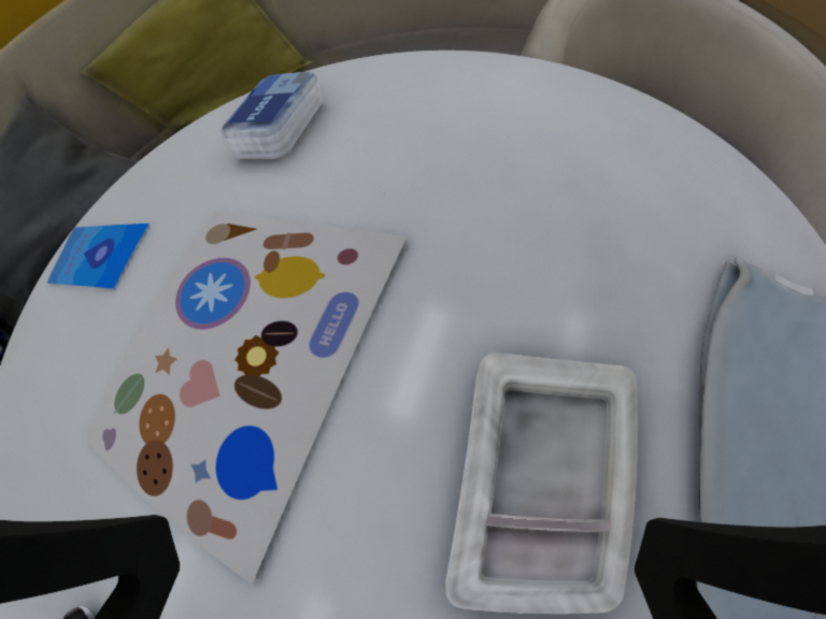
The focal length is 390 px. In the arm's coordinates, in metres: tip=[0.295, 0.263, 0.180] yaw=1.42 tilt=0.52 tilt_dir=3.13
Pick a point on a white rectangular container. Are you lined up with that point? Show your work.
White rectangular container: at (536, 509)
Where the gripper would land: (428, 531)
Error right in the image ≈ 0.047 m
Error up in the image ≈ 0.008 m
Image right, in the arm's axes = (cos(yaw), sin(yaw)) = (cos(1.42), sin(1.42)) = (0.150, 0.989)
Image up, in the arm's axes = (-sin(yaw), cos(yaw)) = (-0.989, 0.150)
Move = error right * image right + error up * image up = 0.047 * (0.150, 0.989) + 0.008 * (-0.989, 0.150) = (-0.001, 0.048) m
New position = tip + move = (0.295, 0.263) + (-0.001, 0.048) = (0.294, 0.311) m
Length of the move = sqrt((-0.001)^2 + 0.048^2) = 0.048 m
Lined up (within 0.02 m)? 0.048 >= 0.02, so no
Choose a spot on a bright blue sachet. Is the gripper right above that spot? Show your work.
Bright blue sachet: at (96, 253)
Where the gripper would land: (428, 531)
Error right in the image ≈ -0.283 m
Error up in the image ≈ 0.179 m
Image right, in the arm's axes = (cos(yaw), sin(yaw)) = (cos(1.42), sin(1.42)) = (0.150, 0.989)
Image up, in the arm's axes = (-sin(yaw), cos(yaw)) = (-0.989, 0.150)
Move = error right * image right + error up * image up = -0.283 * (0.150, 0.989) + 0.179 * (-0.989, 0.150) = (-0.219, -0.253) m
New position = tip + move = (0.295, 0.263) + (-0.219, -0.253) = (0.076, 0.010) m
Length of the move = sqrt((-0.219)^2 + (-0.253)^2) = 0.335 m
Lined up (within 0.02 m)? 0.335 >= 0.02, so no
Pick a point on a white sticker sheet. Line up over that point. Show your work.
White sticker sheet: at (169, 429)
Where the gripper would land: (428, 531)
Error right in the image ≈ -0.147 m
Error up in the image ≈ 0.041 m
Image right, in the arm's axes = (cos(yaw), sin(yaw)) = (cos(1.42), sin(1.42)) = (0.150, 0.989)
Image up, in the arm's axes = (-sin(yaw), cos(yaw)) = (-0.989, 0.150)
Move = error right * image right + error up * image up = -0.147 * (0.150, 0.989) + 0.041 * (-0.989, 0.150) = (-0.063, -0.139) m
New position = tip + move = (0.295, 0.263) + (-0.063, -0.139) = (0.232, 0.124) m
Length of the move = sqrt((-0.063)^2 + (-0.139)^2) = 0.153 m
Lined up before the move (within 0.02 m)? 0.153 >= 0.02, so no
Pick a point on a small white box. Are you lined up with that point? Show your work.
Small white box: at (269, 118)
Where the gripper would land: (428, 531)
Error right in the image ≈ -0.117 m
Error up in the image ≈ 0.270 m
Image right, in the arm's axes = (cos(yaw), sin(yaw)) = (cos(1.42), sin(1.42)) = (0.150, 0.989)
Image up, in the arm's axes = (-sin(yaw), cos(yaw)) = (-0.989, 0.150)
Move = error right * image right + error up * image up = -0.117 * (0.150, 0.989) + 0.270 * (-0.989, 0.150) = (-0.285, -0.075) m
New position = tip + move = (0.295, 0.263) + (-0.285, -0.075) = (0.010, 0.188) m
Length of the move = sqrt((-0.285)^2 + (-0.075)^2) = 0.295 m
Lined up (within 0.02 m)? 0.295 >= 0.02, so no
